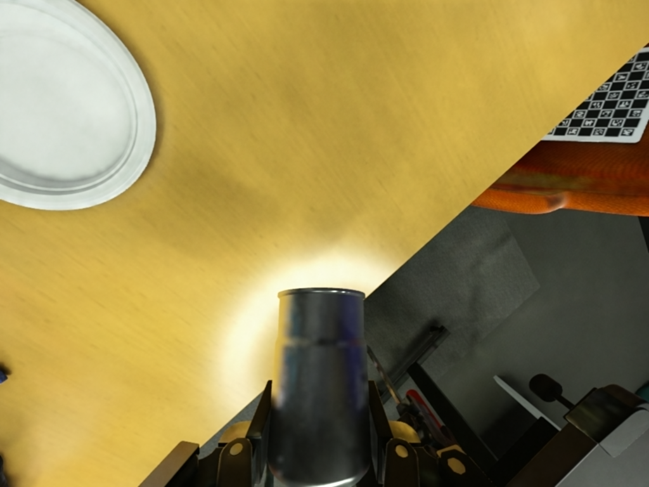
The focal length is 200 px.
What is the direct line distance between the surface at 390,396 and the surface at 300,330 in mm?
1450

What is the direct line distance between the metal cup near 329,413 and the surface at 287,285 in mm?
174

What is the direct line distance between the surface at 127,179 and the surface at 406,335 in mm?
1396

